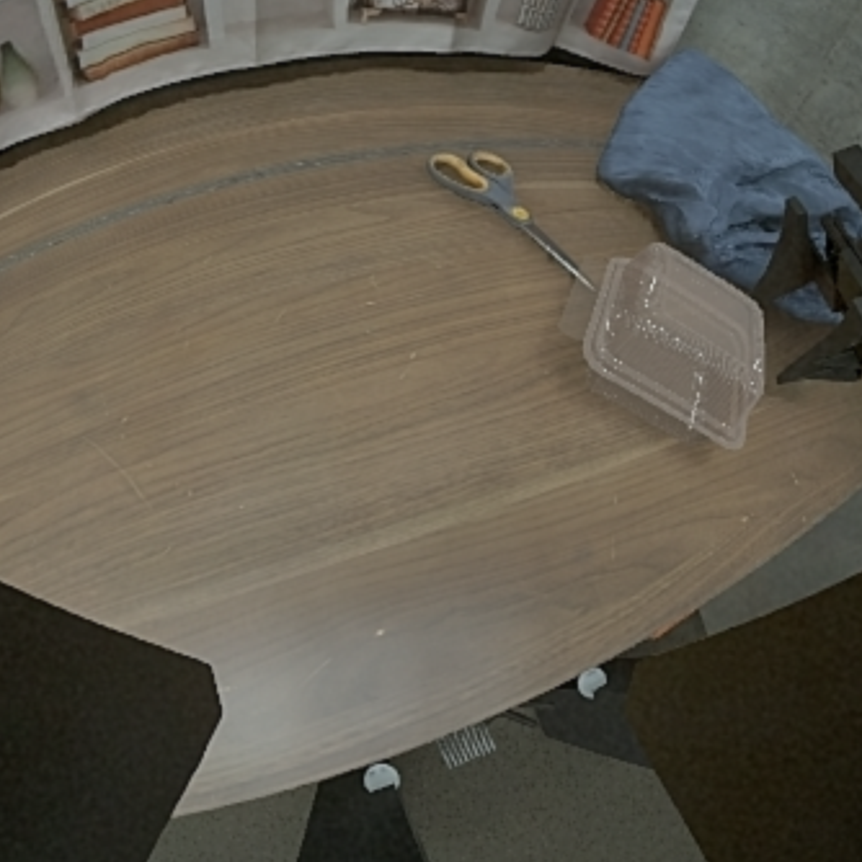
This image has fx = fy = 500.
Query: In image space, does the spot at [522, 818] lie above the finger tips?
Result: no
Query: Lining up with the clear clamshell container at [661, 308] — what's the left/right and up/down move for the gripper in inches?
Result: right by 5.7, up by 3.5
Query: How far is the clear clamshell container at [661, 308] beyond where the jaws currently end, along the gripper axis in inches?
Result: 8.3
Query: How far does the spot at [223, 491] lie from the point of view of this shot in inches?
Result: 10.8
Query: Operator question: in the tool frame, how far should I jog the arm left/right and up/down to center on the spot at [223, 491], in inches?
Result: left by 4.5, down by 0.8
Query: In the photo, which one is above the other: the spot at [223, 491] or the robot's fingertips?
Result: the spot at [223, 491]
